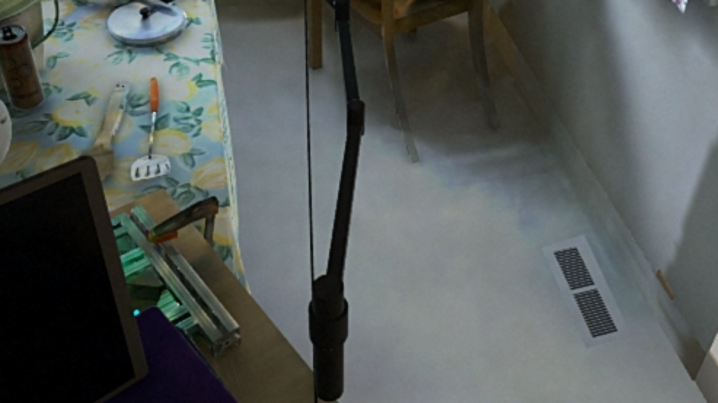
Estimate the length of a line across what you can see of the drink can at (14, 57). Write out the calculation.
Physical size ≈ 15.7 cm
Opposite edges: (5, 24), (30, 108)
Size in the image = √((30 − 5)² + (108 − 24)²) = 88 px
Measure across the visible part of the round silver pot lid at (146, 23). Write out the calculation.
Physical size ≈ 15.8 cm
Opposite edges: (106, 23), (187, 23)
Size in the image = 187 − 106 = 81 px
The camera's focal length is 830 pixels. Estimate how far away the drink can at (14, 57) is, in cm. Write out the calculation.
Distance from the camera = focal length × physical size ÷ size in the image = 830 × 15.7 ÷ 88 = 148.1 cm
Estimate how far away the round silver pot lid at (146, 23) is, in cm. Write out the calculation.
Distance from the camera = focal length × physical size ÷ size in the image = 830 × 15.8 ÷ 81 = 161.9 cm
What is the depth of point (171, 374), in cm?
78.2
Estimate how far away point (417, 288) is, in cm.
220.3
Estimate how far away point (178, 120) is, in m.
1.517
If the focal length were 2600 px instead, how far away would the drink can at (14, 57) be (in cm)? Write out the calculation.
Distance from the camera = focal length × physical size ÷ size in the image = 2600 × 15.7 ÷ 88 = 463.9 cm
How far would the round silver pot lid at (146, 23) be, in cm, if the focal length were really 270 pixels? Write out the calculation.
Distance from the camera = focal length × physical size ÷ size in the image = 270 × 15.8 ÷ 81 = 52.7 cm
